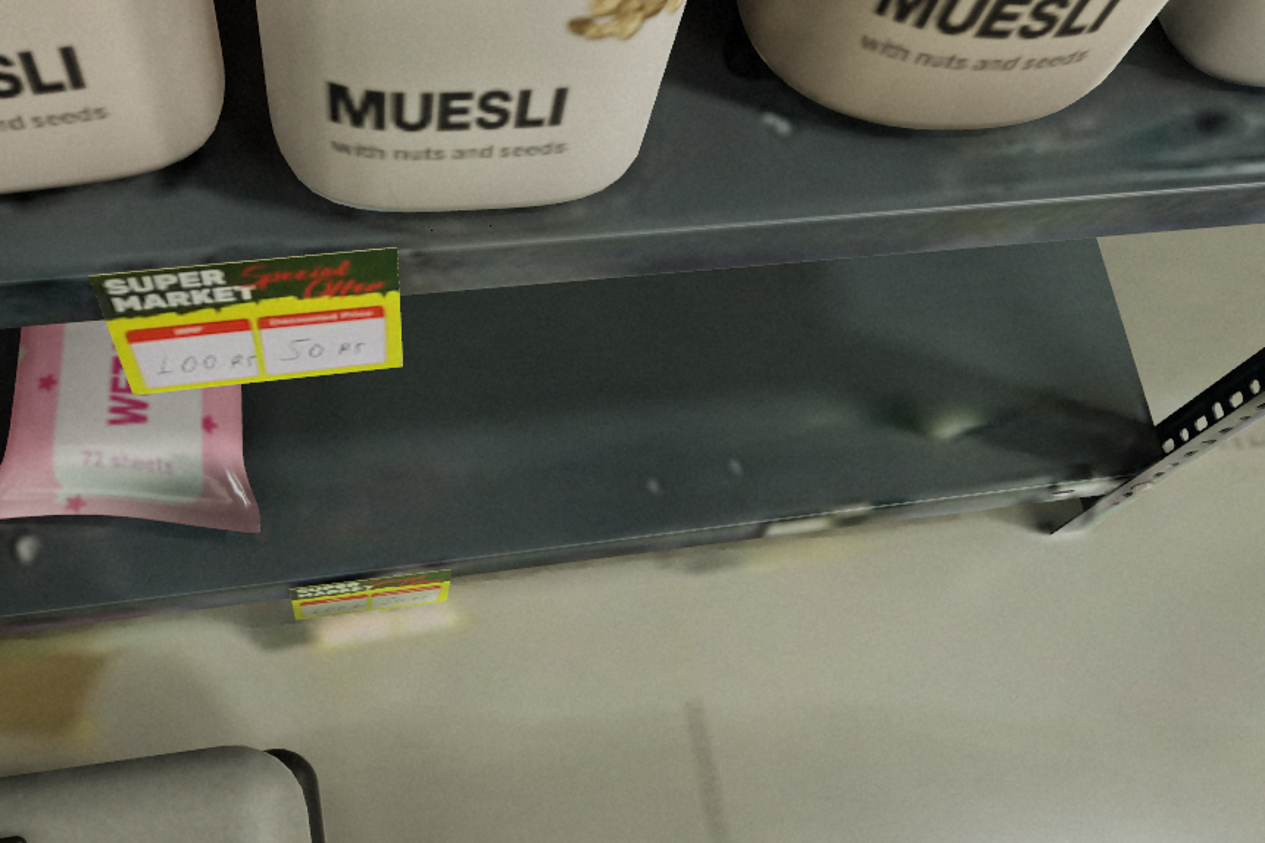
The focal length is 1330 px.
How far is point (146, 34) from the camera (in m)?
0.39
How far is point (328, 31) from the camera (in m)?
0.37
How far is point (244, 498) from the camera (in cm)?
79.7
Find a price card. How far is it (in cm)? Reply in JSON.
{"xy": [190, 334], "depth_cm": 47.4}
